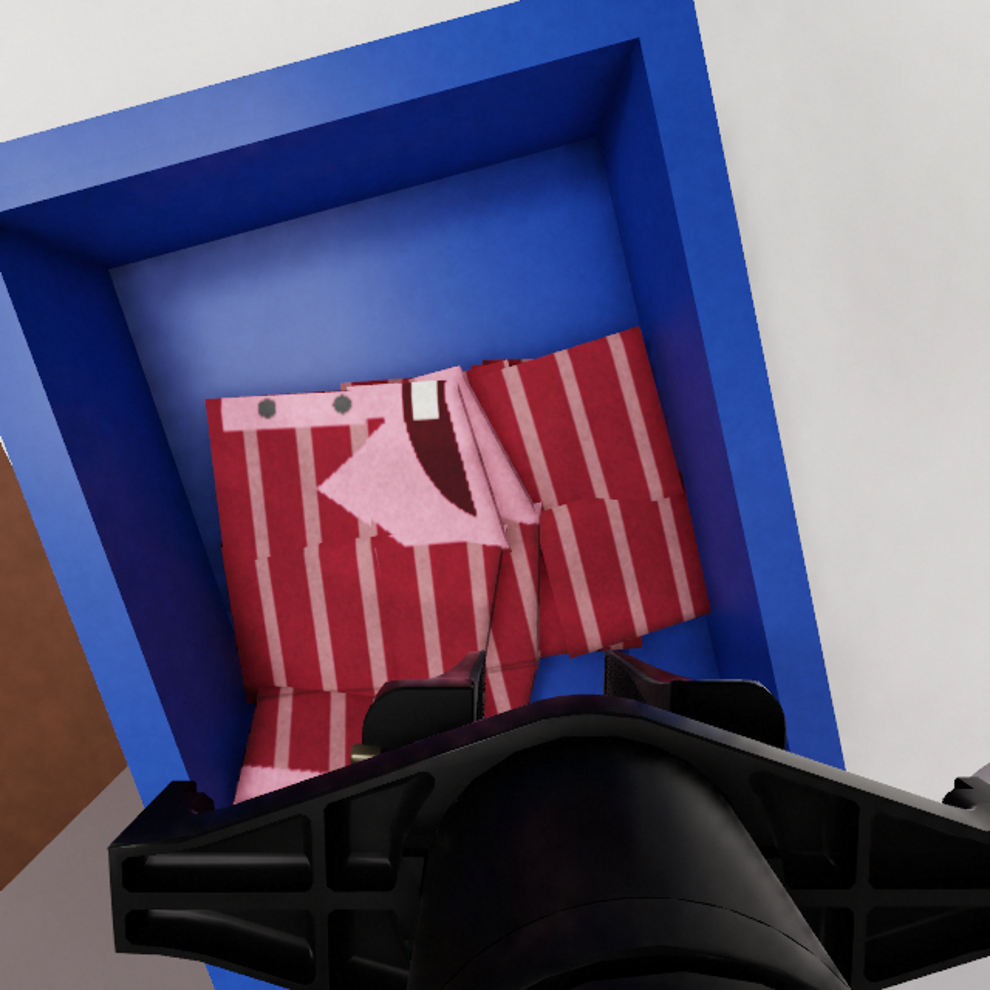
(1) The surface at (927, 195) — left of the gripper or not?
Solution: No.
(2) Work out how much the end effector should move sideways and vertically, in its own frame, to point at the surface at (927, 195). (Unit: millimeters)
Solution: Right 203 millimeters and up 206 millimeters.
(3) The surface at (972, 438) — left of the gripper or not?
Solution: No.
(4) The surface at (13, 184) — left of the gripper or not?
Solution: Yes.
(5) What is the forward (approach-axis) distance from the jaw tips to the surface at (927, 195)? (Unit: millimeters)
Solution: 117 millimeters.
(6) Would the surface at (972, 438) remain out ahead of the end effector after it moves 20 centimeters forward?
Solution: No.
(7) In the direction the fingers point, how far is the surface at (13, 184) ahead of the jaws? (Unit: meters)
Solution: 0.029 meters.
